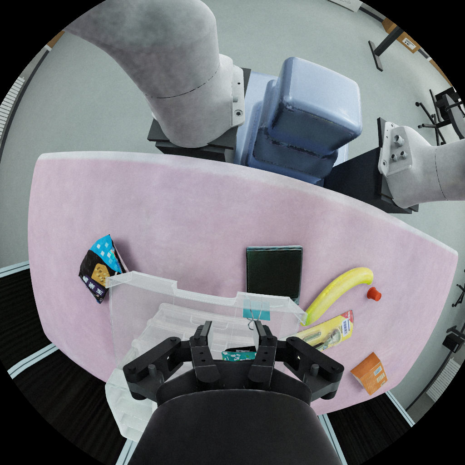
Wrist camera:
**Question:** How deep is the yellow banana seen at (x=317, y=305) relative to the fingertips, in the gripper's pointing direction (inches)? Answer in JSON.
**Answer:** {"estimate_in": 5.8}

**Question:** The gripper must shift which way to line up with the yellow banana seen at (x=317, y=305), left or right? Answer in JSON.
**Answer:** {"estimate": "right"}

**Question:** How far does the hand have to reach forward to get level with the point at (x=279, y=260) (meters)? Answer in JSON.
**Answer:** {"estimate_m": 0.142}

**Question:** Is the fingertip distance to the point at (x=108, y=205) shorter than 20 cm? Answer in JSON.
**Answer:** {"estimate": false}

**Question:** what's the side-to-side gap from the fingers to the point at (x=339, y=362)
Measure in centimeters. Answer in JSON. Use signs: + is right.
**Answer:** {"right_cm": 29.9}

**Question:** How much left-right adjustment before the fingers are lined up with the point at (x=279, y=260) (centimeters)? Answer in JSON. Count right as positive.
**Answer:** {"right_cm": 8.3}

